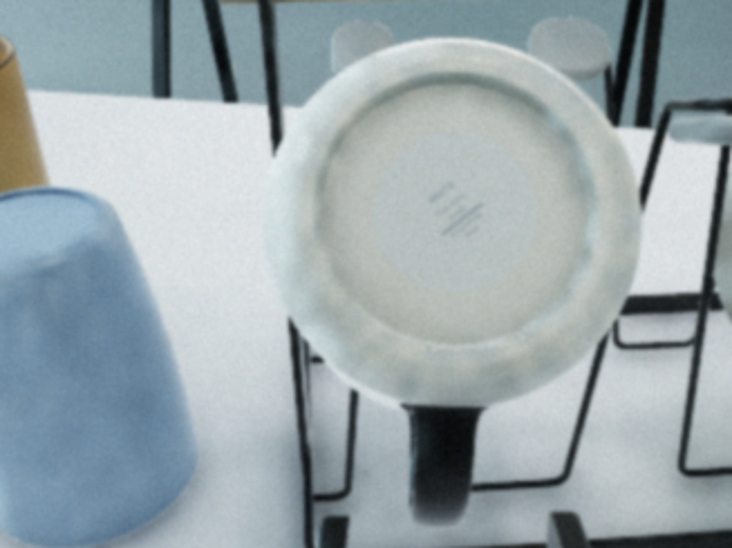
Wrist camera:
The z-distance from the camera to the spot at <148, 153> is 558 mm.
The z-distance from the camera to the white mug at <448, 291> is 181 mm.
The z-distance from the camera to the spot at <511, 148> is 186 mm.
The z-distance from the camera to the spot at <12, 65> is 329 mm.
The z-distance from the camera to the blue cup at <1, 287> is 239 mm.
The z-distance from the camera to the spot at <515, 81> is 185 mm.
